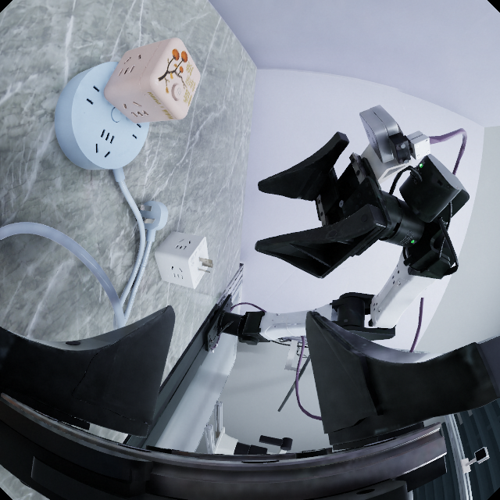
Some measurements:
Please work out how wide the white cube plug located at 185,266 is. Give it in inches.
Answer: 3.5
